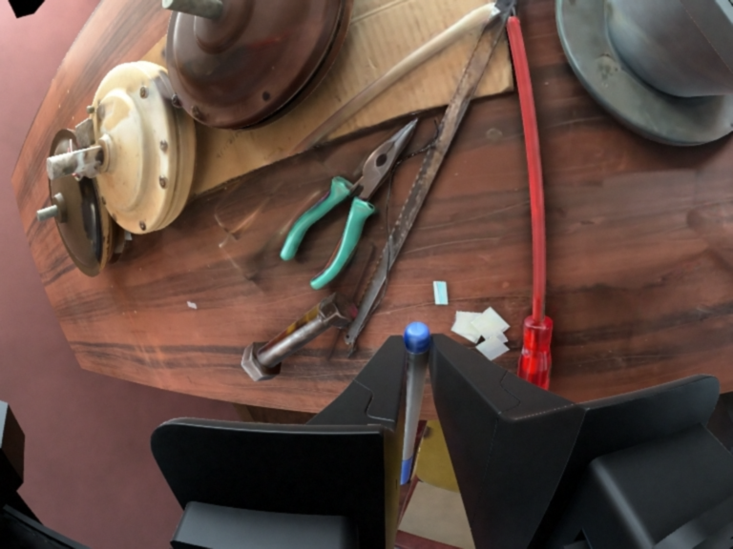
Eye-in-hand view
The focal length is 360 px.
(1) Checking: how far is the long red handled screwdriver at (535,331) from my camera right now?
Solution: ~0.228 m
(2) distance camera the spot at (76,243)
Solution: ~0.399 m
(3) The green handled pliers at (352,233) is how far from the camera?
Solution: ~0.269 m
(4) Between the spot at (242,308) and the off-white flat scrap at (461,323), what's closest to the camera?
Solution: the off-white flat scrap at (461,323)
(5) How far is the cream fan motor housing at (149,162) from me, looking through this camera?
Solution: ~0.278 m
